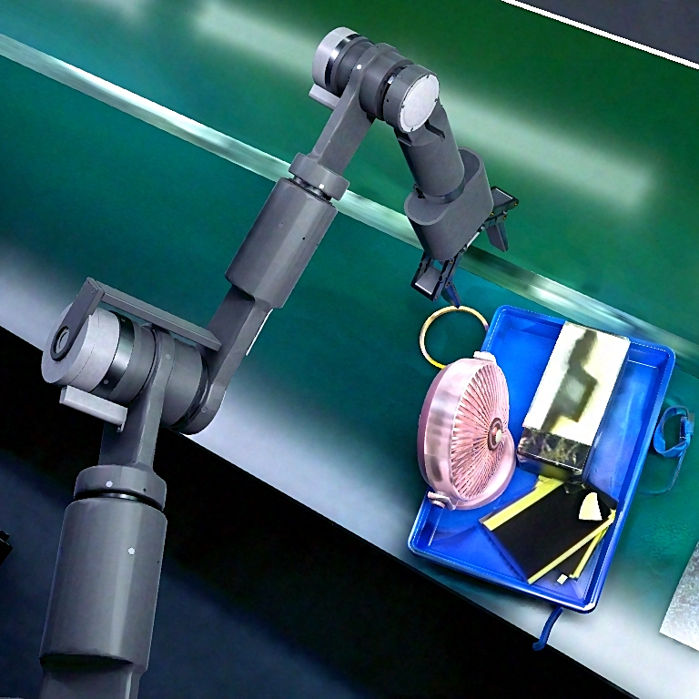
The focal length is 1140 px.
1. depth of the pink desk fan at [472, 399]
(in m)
1.18 m
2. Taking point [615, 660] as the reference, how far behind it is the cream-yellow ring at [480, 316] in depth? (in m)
0.19 m
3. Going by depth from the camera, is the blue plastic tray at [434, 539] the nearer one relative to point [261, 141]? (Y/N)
Y
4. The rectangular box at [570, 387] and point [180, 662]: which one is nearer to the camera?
the rectangular box at [570, 387]
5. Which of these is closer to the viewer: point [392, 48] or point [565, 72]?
point [392, 48]
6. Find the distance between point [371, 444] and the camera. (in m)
1.34 m
